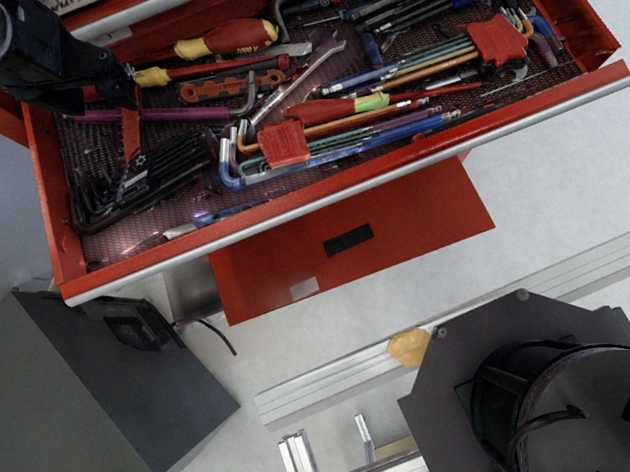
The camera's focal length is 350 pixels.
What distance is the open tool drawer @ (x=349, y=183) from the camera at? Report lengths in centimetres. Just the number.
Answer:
29.1
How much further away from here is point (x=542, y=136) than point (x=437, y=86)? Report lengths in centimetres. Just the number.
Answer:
81.2
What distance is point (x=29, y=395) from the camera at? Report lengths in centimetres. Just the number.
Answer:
62.6
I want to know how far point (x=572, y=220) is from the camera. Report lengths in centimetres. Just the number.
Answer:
107.3
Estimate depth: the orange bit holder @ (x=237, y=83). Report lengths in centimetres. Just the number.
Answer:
35.0
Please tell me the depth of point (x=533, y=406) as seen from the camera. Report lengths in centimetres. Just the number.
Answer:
15.6
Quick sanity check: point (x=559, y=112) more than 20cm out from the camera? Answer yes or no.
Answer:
Yes.
